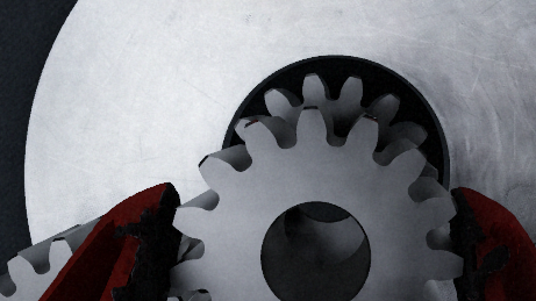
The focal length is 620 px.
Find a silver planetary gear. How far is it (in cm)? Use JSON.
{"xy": [395, 233], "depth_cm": 8.7}
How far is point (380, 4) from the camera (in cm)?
13.8
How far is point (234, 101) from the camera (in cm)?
13.7
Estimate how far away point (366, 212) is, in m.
0.087
